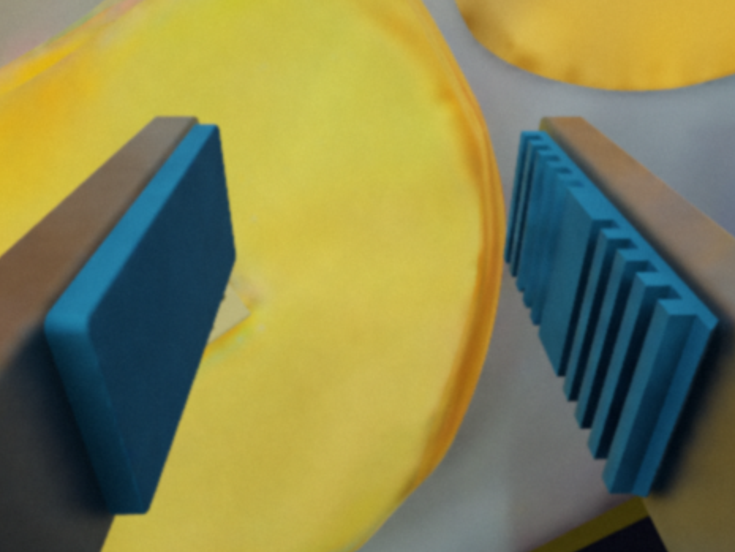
I'd like the distance from the camera to point column 76, row 549.
Answer: about 4.5 centimetres
I'd like the distance from the camera to point column 351, row 200.
Answer: about 15.2 centimetres
I'd like the distance from the camera to point column 245, row 377.
Answer: about 15.9 centimetres
I'd like the distance from the camera to point column 75, row 57.
Answer: about 15.1 centimetres
I'd like the distance from the camera to point column 275, row 353.
Answer: about 15.8 centimetres
